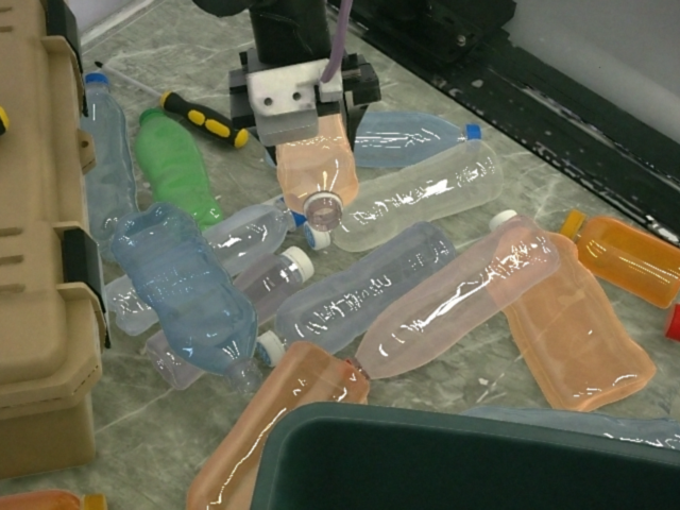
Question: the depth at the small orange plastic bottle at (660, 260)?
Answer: 0.921 meters

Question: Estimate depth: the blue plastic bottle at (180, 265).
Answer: 0.862 meters

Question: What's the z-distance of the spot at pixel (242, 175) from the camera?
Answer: 1.027 meters

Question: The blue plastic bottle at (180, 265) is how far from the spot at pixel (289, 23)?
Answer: 0.266 meters

